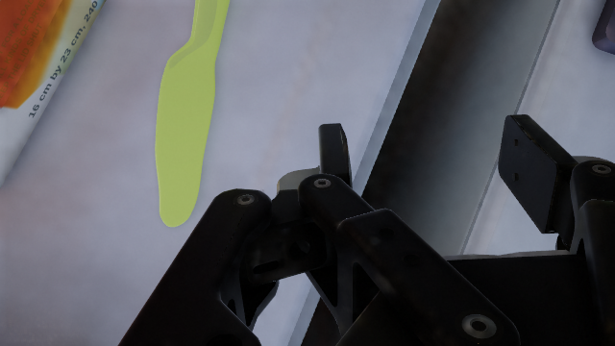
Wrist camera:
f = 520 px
Do you know how far the fingertips are from the yellow-green utensil? Give it in centimetres. Round it. Digits only. -> 12
Do you know how far the fingertips are from the point at (9, 152)? Give it in centimetres. Round it. Digits only. -> 18
Do you know how far the fingertips are from the point at (383, 56)? Give it in centimetres. Round it. Digits only. -> 8
